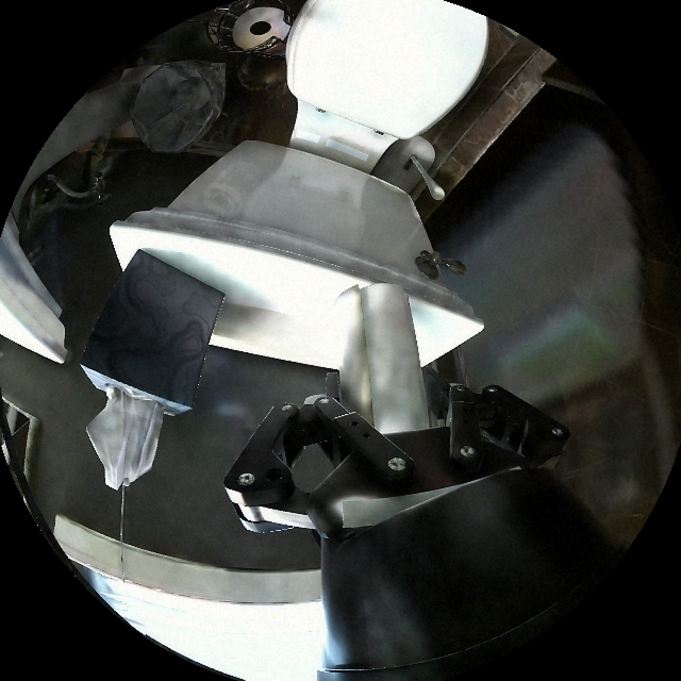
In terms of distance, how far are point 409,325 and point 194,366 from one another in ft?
0.61

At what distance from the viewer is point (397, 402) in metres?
0.12

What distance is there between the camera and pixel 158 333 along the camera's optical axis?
6.92 inches

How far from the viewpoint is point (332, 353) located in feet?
1.21

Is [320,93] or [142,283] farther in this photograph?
[320,93]

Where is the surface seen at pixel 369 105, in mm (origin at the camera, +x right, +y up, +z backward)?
(55, 439, -306)

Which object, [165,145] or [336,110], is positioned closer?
[336,110]

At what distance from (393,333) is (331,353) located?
0.24 m

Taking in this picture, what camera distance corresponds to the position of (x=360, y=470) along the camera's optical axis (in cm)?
7.4

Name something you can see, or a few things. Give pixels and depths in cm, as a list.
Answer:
- bin liner [177, 131]: 41.9 cm
- tissue box [177, 308]: 19.7 cm
- toilet [289, 71]: 25.1 cm

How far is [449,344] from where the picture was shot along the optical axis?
1.102 ft

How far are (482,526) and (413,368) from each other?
0.11 metres

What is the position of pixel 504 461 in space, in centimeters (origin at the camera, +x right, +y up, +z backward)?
(5.9, -4.4, -6.7)

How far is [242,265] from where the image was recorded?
0.21 meters

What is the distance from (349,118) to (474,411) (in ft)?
1.71

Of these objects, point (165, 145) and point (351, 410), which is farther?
point (165, 145)

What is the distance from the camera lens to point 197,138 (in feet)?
1.36

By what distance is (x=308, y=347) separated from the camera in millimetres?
353
